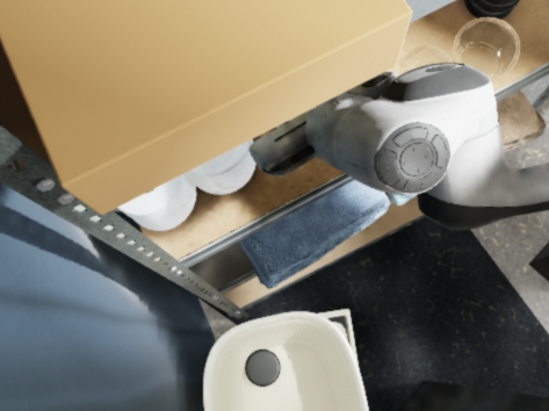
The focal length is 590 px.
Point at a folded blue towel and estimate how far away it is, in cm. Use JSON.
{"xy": [352, 225], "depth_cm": 104.2}
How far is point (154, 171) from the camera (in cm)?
39.0
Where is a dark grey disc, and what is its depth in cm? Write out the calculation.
Location: (261, 370)
Edge pixels: (250, 355), (275, 380)
Size in pixels = √((275 − 250)² + (380 − 355)²) = 35 px
True size ≈ 7.7 cm
Depth = focal length × true size / size in pixels = 590 × 7.7 / 35 = 129.8 cm
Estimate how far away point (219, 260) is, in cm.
124.0
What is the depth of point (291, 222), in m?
1.02
